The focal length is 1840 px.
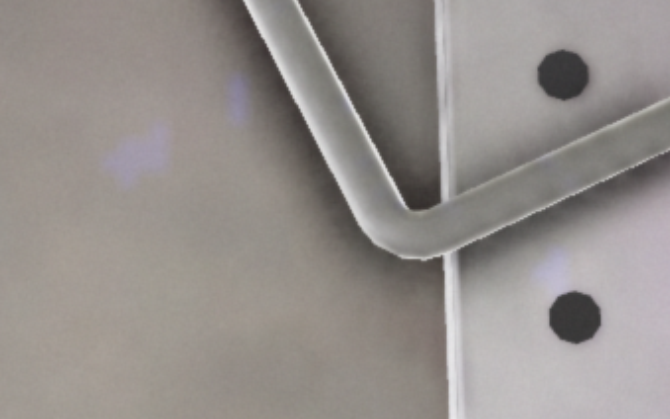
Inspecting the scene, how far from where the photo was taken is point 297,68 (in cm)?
18.9

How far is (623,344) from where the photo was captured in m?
0.18

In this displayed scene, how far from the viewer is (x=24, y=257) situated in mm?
197

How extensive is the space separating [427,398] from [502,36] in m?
0.04

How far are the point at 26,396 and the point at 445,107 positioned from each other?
53 millimetres

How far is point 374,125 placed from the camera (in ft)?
0.66

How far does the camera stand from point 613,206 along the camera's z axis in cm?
18.5

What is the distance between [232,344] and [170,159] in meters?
0.02

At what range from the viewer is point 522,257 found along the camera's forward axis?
0.603 feet

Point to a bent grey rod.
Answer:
(467, 222)

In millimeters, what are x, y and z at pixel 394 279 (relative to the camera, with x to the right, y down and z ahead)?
(6, 7, 197)

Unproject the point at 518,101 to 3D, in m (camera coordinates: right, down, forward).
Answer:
(0.019, -0.011, 0.187)

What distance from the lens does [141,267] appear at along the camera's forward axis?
197 millimetres

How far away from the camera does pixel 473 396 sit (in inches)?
7.12
